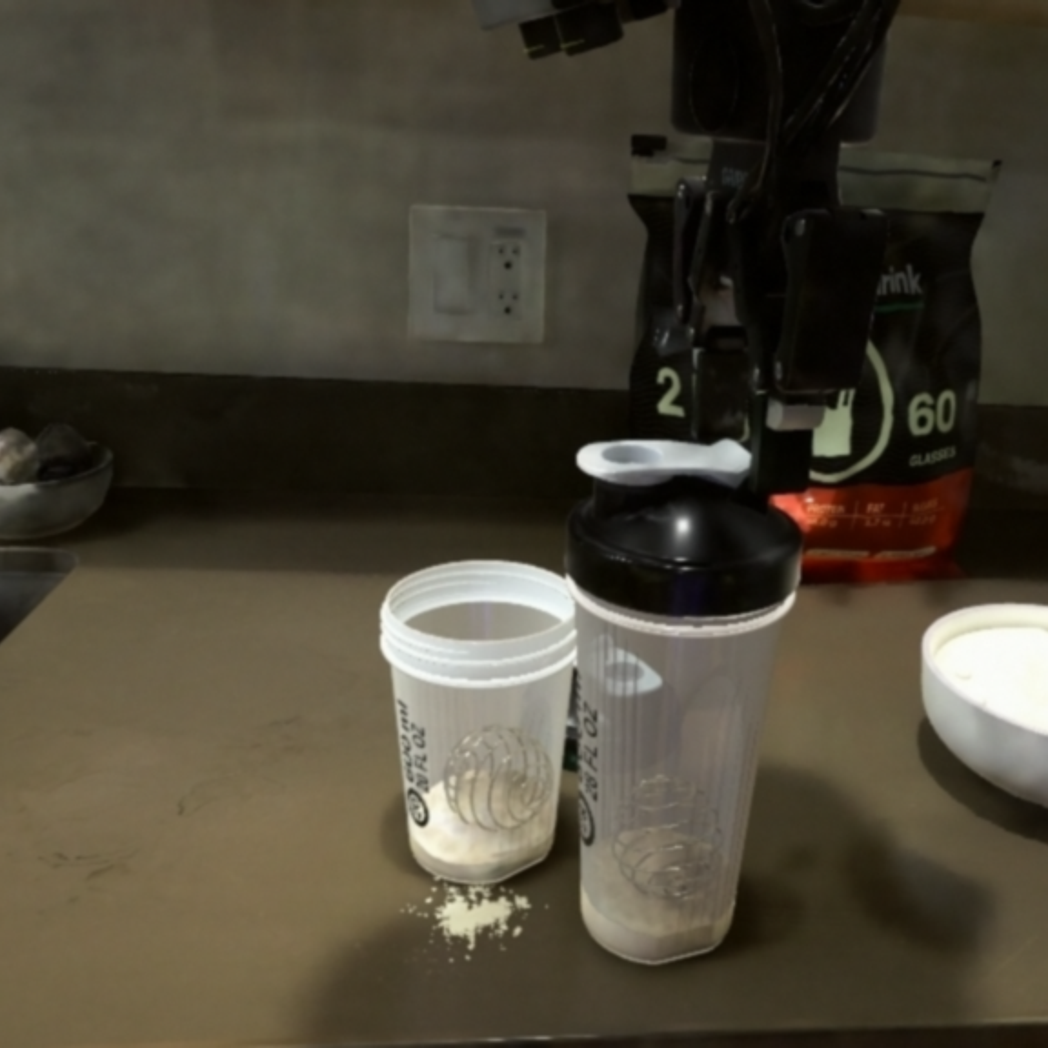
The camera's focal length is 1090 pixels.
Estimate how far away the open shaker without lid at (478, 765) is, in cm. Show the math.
Real size: about 15.3 cm
Opposite edges: (478, 560), (478, 883)
Apparent size = 883 - 560 = 323 px
Depth = focal length * real size / apparent size = 1090 * 15.3 / 323 = 51.6 cm
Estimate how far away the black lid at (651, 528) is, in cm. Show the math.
Real size: about 9.4 cm
Opposite edges: (565, 528), (800, 528)
Apparent size = 800 - 565 = 235 px
Depth = focal length * real size / apparent size = 1090 * 9.4 / 235 = 43.6 cm
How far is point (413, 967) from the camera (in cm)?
46.6
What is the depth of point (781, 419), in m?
0.38
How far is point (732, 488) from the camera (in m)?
0.43
